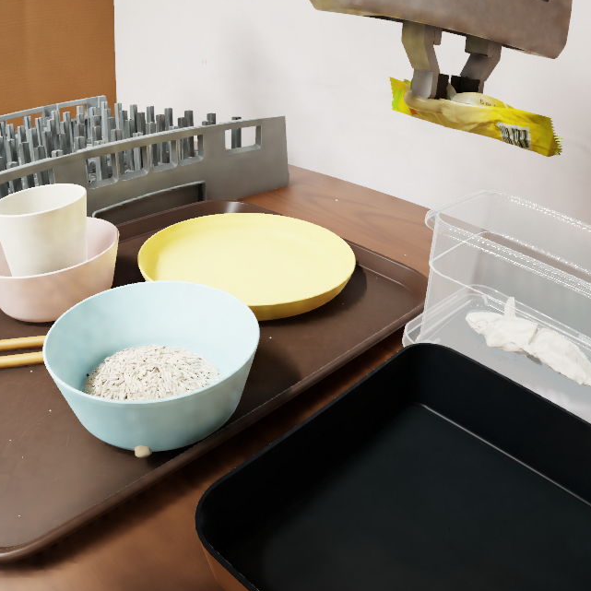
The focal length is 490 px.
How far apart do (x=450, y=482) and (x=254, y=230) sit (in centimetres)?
33.1

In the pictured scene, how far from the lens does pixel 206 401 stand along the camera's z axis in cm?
22.4

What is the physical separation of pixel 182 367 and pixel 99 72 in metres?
1.04

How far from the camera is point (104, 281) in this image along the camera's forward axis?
358 mm

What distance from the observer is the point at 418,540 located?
0.21 meters

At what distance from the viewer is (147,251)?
420 mm

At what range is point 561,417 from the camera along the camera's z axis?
23.5 cm

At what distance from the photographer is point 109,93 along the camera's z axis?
3.564 ft

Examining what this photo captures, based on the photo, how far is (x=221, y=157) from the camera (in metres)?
0.58

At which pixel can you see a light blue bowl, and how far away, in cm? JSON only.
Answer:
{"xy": [69, 351], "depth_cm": 26.6}

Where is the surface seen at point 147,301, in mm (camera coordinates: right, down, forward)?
(-96, 3, 307)

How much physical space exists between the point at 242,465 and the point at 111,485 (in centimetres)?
8.0

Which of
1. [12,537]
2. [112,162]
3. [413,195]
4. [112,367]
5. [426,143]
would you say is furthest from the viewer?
[413,195]

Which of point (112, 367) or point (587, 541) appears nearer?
point (587, 541)

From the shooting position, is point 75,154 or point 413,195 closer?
point 75,154

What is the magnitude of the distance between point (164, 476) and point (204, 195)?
42.1 centimetres

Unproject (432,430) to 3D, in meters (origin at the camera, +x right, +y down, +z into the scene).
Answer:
(0.082, 0.078, 0.275)

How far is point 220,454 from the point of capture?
9.90 inches
